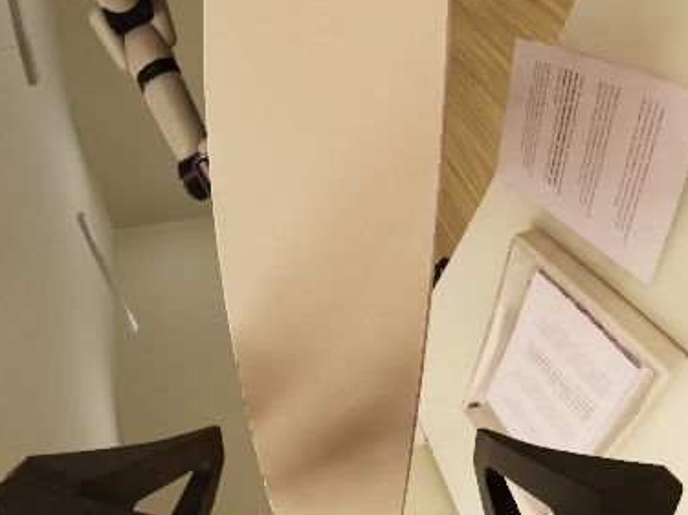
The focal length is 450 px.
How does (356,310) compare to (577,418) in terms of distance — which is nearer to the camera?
(356,310)

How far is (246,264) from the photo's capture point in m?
0.088

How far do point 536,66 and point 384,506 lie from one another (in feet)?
1.784

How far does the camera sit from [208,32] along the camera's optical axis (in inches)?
2.62

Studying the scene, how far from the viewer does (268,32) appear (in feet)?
0.219

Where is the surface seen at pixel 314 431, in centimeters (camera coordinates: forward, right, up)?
(11.2, -0.8, -4.6)

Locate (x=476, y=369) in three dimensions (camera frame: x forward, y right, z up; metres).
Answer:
(0.713, 0.217, -0.191)

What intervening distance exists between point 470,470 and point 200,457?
0.913 m

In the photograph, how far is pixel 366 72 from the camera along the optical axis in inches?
2.76

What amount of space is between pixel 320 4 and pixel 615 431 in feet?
1.784

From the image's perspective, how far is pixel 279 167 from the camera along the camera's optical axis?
0.257 ft

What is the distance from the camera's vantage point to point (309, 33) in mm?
67

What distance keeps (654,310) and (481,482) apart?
408mm

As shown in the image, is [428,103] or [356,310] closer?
[428,103]

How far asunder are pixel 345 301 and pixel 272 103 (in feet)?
0.138

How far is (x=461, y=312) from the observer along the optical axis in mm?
817

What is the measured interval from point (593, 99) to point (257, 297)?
1.582ft

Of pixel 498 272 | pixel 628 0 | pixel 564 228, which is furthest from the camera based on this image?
pixel 498 272

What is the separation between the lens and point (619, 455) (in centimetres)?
47.7

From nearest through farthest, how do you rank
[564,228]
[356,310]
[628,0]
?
[356,310] → [628,0] → [564,228]

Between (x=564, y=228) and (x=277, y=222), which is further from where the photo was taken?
(x=564, y=228)

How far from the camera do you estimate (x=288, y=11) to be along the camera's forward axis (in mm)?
65

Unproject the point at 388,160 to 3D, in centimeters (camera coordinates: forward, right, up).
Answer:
(7.8, 0.8, 1.7)
